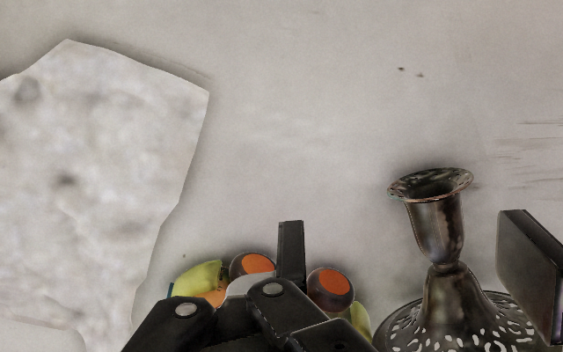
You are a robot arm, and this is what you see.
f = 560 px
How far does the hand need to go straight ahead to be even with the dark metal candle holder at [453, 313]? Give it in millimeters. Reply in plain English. Around 78 mm to go.
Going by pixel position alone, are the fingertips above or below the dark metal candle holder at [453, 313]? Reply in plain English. In the picture, the fingertips are above the dark metal candle holder at [453, 313].
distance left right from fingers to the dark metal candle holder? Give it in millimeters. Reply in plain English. Approximately 47 mm to the right.
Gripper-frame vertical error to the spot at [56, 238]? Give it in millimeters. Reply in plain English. The gripper should go 55 mm down.
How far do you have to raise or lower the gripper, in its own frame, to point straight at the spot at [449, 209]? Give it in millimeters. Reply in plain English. The gripper should go 24 mm down.
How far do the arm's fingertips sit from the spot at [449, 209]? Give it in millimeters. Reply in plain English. Approximately 95 mm.
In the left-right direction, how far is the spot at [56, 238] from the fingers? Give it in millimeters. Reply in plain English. Roughly 157 mm to the left.
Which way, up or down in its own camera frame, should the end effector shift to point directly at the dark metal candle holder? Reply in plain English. Move the hand down.
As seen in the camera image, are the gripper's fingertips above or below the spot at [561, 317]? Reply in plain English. In the camera image, the gripper's fingertips are above the spot at [561, 317].
